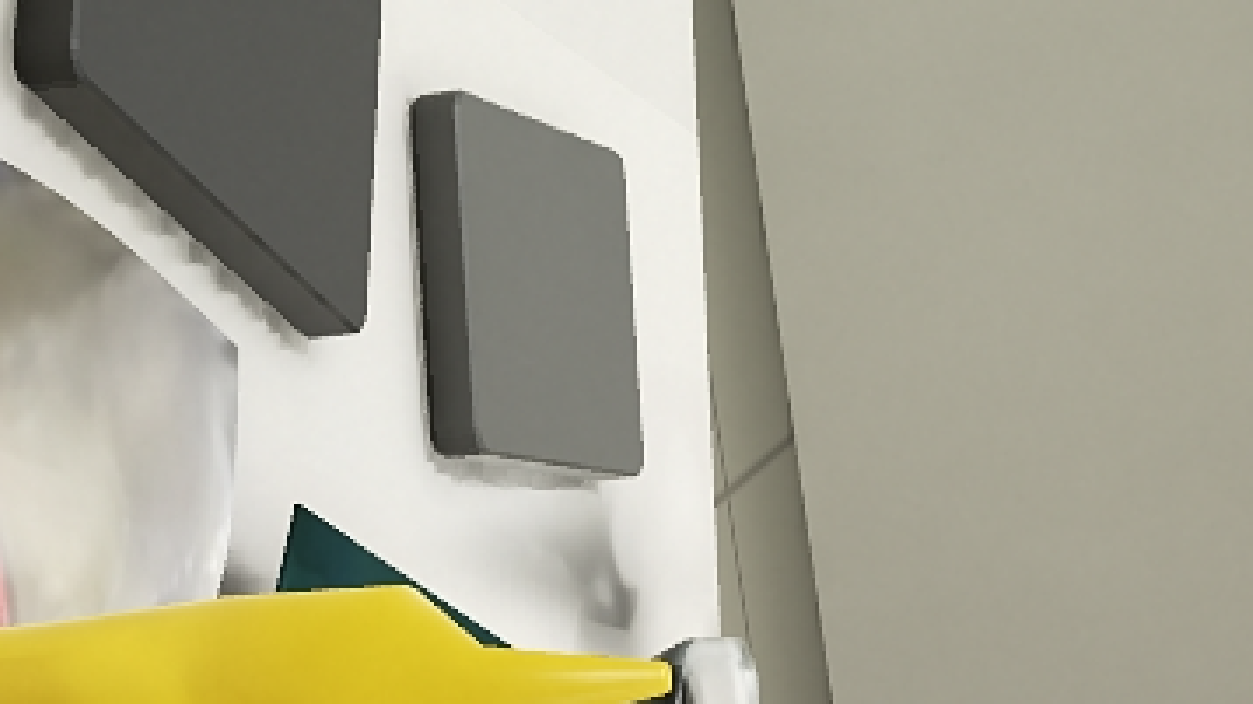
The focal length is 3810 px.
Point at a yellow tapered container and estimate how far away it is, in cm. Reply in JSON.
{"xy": [313, 667], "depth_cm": 48.5}
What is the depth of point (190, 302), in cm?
71.4
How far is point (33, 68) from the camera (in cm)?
65.9
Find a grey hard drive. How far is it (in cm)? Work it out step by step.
Location: (495, 176)
Edges: (515, 112), (538, 472)
Span in pixels = √((538 − 515)² + (472 − 112)²) = 361 px
Physical span ≈ 8.2 cm
Distance = focal length × physical span ÷ span in pixels = 3810 × 8.2 ÷ 361 = 86.5 cm
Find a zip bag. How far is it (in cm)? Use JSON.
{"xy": [19, 401], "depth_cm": 63.0}
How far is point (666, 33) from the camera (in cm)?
102.3
